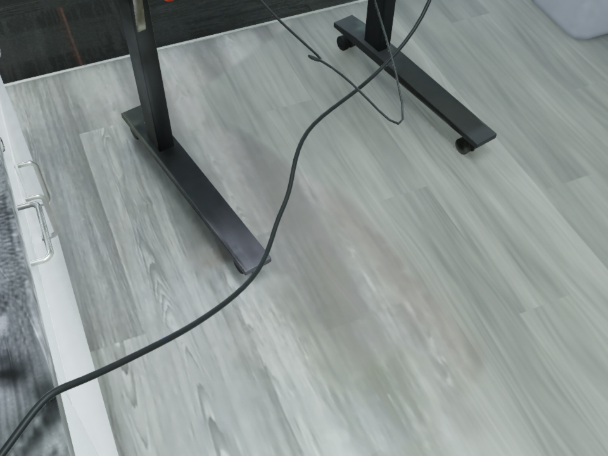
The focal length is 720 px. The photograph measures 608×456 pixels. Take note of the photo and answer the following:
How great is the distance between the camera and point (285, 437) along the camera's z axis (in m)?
1.55

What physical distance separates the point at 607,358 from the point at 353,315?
594mm

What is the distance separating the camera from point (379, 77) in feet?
7.56

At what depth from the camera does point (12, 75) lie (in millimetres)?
2271

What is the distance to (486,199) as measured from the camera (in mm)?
1989

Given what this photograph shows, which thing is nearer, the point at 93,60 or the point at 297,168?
the point at 297,168

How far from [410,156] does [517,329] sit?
1.990 feet

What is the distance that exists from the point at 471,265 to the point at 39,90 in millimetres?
1405

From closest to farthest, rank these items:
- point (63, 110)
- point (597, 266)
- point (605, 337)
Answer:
1. point (605, 337)
2. point (597, 266)
3. point (63, 110)

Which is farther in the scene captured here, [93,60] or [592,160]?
[93,60]

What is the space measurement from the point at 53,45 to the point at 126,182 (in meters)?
0.69

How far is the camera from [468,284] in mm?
1810

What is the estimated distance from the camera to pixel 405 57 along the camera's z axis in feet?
7.21

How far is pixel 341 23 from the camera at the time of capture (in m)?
2.31

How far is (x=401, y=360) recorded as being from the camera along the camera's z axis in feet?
5.48

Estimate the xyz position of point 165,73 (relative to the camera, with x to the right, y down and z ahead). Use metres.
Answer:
(-0.440, -0.491, 2.293)

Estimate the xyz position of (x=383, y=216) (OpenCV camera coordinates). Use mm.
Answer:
(213, -31, 1943)

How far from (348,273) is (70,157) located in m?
0.87

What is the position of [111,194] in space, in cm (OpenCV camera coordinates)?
(-52.5, -9.1, 196.8)

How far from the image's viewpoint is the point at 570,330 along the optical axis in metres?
1.73

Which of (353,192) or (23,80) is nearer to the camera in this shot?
(353,192)

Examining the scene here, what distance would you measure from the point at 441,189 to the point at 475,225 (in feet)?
0.48

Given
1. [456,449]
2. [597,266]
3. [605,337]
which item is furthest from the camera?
[597,266]
